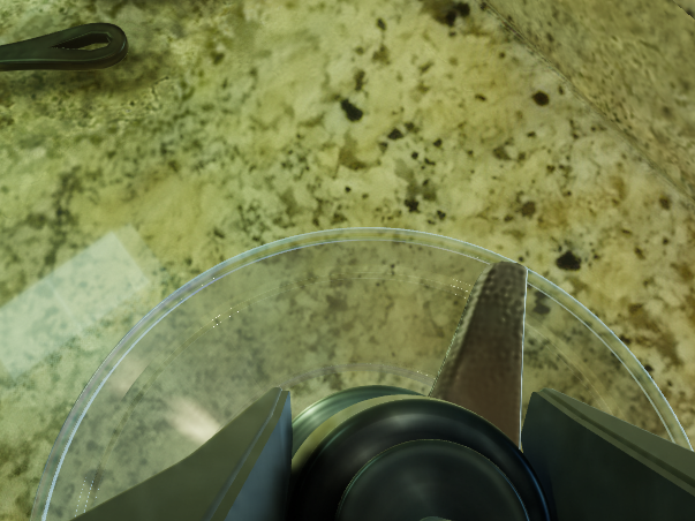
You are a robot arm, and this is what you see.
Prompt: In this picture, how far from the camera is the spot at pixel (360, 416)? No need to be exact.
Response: 10cm.

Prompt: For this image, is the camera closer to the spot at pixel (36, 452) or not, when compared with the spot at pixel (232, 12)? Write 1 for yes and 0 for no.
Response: 1

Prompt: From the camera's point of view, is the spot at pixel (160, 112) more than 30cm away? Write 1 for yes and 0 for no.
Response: 1

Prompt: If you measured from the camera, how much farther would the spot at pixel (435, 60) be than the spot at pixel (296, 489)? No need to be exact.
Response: 35cm.

